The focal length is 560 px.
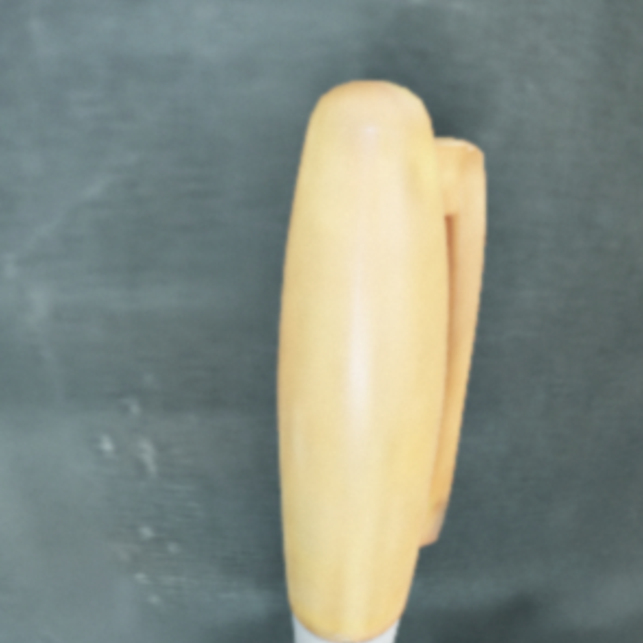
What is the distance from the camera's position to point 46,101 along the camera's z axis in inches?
2.03

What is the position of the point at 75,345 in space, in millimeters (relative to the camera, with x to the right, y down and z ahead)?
(-30, 3, 65)

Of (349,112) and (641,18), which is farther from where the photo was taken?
(641,18)

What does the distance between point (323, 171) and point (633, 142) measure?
1.91 inches

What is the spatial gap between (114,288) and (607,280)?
2.45 inches

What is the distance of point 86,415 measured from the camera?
2.74 inches

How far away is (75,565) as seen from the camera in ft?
0.273

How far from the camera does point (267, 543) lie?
0.083 meters

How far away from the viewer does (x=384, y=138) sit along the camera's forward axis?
3.2cm

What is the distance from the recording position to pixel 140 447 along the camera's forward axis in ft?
0.238

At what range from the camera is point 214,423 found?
0.235 feet

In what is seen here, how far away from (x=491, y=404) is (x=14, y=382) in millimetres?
65

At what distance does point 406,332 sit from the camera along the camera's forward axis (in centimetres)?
3.6

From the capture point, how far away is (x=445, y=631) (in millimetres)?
101

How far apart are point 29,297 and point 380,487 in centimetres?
4.7

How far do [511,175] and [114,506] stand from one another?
7.1 cm

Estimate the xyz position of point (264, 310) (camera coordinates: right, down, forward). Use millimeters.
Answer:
(-7, -1, 65)

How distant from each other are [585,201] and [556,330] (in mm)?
18

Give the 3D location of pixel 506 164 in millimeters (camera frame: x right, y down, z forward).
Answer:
(21, -18, 60)
